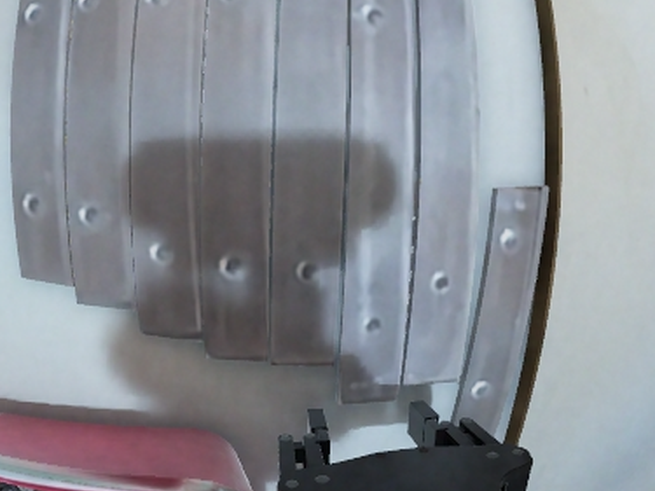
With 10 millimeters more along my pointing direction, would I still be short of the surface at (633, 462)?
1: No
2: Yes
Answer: 2
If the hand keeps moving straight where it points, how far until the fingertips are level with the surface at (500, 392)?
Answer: 9 millimeters
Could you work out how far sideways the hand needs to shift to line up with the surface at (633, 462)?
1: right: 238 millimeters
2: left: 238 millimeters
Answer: 1
